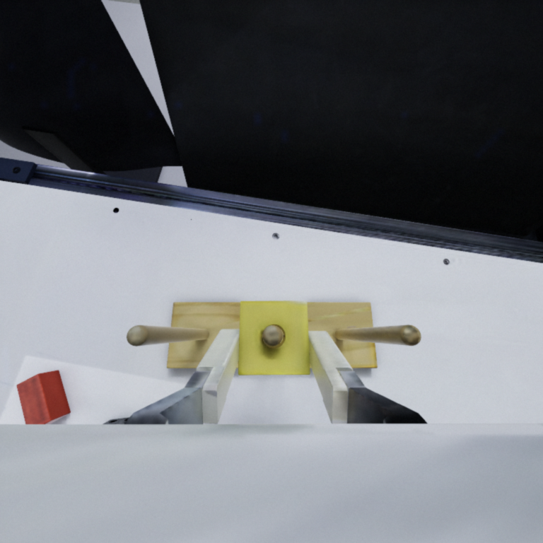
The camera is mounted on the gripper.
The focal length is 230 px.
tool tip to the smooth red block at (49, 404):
31.4 centimeters
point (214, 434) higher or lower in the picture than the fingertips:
lower
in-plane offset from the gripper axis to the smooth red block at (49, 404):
left 27.6 centimeters, down 11.9 centimeters
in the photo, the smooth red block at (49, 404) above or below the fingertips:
below
